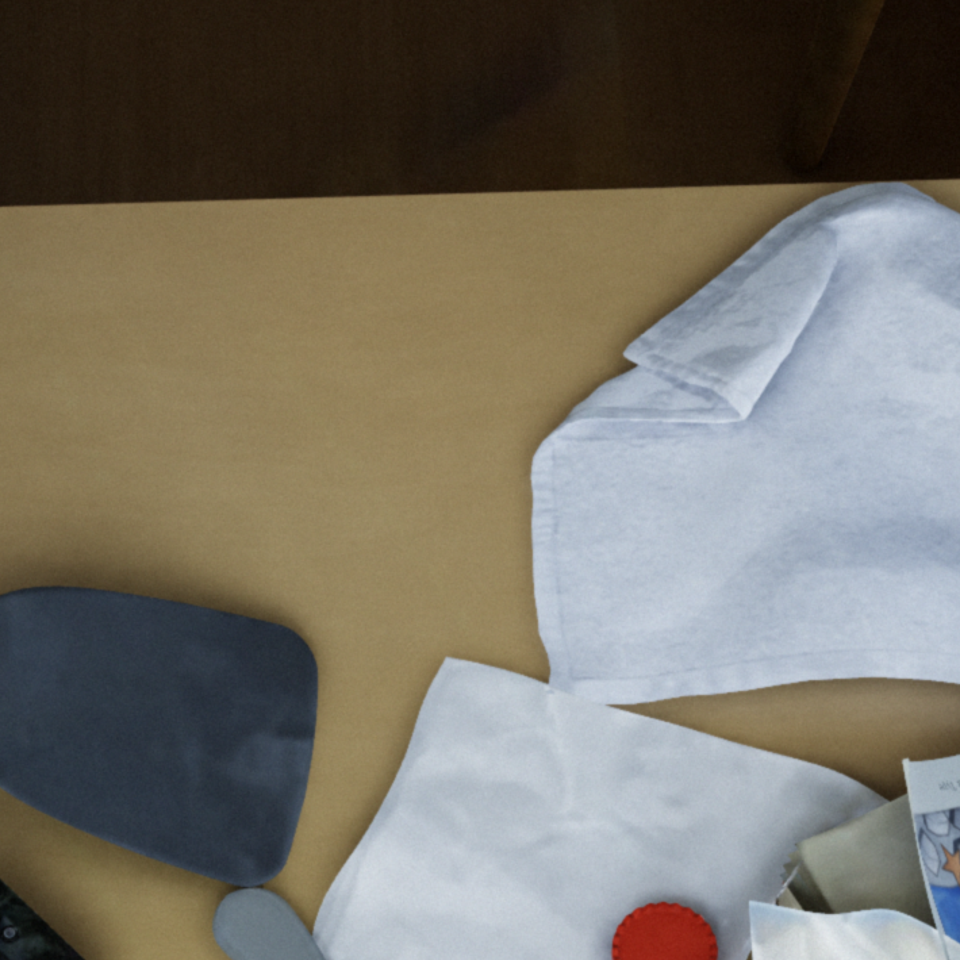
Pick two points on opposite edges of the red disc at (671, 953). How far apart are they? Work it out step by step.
Real size: about 3.2 cm
Edge pixels: (611, 953), (717, 953)
Apparent size = 717 - 611 = 106 px
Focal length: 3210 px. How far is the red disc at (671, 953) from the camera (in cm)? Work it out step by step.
Distance = focal length * real size / apparent size = 3210 * 3.2 / 106 = 96.9 cm
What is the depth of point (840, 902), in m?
0.940
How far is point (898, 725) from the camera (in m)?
1.011
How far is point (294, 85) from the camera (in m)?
2.122
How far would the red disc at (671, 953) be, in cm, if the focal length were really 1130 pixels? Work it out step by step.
Distance = focal length * real size / apparent size = 1130 * 3.2 / 106 = 34.1 cm
